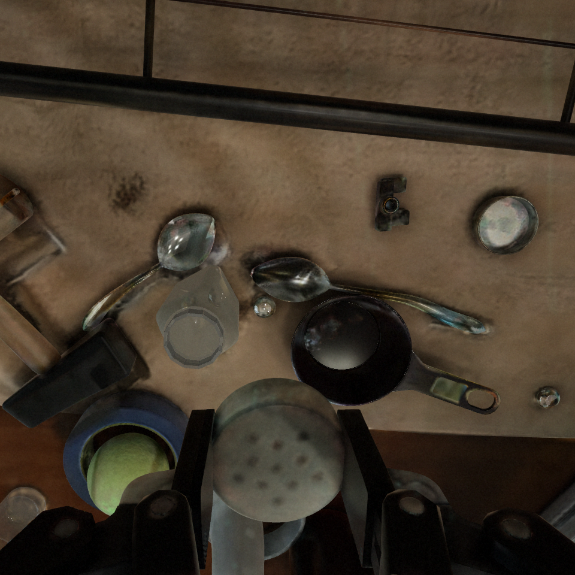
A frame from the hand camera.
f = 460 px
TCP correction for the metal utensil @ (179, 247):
left by 6.3 centimetres, then up by 1.7 centimetres
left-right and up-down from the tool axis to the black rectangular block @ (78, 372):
left by 13.8 centimetres, then down by 7.2 centimetres
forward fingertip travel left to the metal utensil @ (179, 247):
22.6 centimetres
